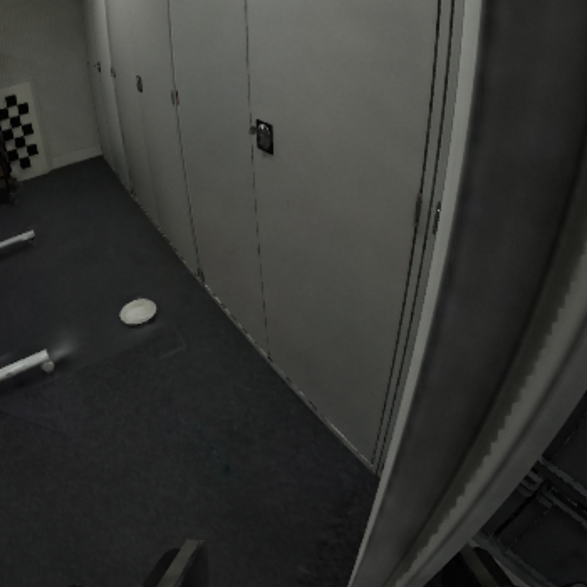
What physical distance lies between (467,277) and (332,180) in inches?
35.51

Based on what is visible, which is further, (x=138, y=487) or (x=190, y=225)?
(x=190, y=225)

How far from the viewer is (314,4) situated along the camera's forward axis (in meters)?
0.739

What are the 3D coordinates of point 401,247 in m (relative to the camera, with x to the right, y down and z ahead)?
(0.218, -0.091, 0.833)

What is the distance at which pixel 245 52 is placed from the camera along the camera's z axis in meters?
1.025

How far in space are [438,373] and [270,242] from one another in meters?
1.254

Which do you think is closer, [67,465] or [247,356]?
[67,465]

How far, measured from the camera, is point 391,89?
2.238ft

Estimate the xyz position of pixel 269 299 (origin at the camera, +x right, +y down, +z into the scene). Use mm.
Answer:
(-86, 21, 1514)

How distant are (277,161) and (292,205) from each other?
4.96 inches

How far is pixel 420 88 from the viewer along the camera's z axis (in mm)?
629

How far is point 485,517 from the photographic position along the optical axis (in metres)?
0.084

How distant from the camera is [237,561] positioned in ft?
3.722

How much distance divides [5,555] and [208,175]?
5.298 ft

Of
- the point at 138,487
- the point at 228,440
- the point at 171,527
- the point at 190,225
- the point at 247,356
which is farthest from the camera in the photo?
the point at 190,225

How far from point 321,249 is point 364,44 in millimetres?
537

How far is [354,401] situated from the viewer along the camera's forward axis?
4.162 feet

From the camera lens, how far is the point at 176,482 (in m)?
1.352

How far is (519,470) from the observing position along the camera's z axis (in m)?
0.069

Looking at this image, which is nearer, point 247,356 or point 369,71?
point 369,71

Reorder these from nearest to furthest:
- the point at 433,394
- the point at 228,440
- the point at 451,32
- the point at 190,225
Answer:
the point at 433,394 → the point at 451,32 → the point at 228,440 → the point at 190,225

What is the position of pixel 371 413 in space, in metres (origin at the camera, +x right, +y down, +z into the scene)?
(0.225, 0.356, 1.209)
